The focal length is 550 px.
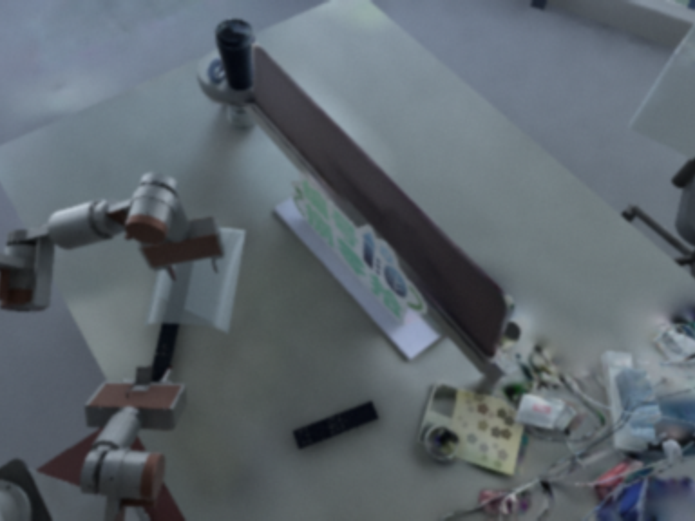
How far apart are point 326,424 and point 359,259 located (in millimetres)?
342

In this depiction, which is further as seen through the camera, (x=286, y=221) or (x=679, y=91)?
(x=679, y=91)

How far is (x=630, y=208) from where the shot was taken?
2.252 m

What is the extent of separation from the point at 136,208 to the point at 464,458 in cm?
75.7

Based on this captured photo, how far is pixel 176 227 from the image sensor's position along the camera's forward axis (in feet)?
3.321

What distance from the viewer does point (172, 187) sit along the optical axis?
0.933m

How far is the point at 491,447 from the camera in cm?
107.7

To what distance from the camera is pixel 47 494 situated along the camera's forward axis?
0.908 m

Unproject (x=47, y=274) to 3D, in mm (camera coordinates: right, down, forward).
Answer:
(-558, 25, 1028)

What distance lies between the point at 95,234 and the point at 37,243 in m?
0.180

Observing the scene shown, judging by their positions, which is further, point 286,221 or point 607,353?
point 286,221

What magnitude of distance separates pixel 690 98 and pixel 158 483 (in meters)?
1.664

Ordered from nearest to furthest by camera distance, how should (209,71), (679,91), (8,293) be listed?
(8,293), (209,71), (679,91)

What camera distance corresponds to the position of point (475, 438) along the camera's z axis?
1084mm

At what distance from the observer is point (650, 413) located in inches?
40.93

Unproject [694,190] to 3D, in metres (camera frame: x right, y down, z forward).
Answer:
(1.113, -0.224, 1.749)

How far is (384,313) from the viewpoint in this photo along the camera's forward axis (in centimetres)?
120.8
